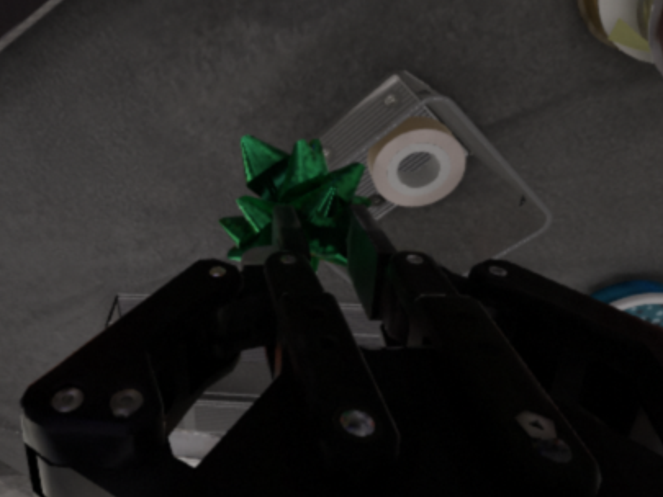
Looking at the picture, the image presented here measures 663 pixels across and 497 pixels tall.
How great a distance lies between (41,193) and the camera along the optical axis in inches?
12.09

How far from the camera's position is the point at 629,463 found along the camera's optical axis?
0.285 feet

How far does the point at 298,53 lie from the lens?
0.266m

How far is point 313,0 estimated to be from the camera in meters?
0.253

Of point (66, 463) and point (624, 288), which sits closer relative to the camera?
point (66, 463)

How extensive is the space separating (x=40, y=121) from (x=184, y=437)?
0.256 meters

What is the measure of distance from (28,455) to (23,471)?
23.49 inches

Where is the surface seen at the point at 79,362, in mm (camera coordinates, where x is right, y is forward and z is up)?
(-46, 82, -20)

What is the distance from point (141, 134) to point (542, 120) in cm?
24.9

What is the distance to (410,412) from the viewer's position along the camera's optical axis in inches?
3.45

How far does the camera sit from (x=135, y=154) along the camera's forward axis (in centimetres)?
29.7

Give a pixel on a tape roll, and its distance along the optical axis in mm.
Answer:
(437, 179), 307 mm

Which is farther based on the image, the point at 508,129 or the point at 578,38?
the point at 508,129

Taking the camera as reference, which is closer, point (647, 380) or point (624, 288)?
point (647, 380)

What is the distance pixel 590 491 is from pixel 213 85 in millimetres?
258

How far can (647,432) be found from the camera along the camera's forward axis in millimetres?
105

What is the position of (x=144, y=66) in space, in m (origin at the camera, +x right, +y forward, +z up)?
(-0.114, 0.263, 0.111)

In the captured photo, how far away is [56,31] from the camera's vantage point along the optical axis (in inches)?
9.48
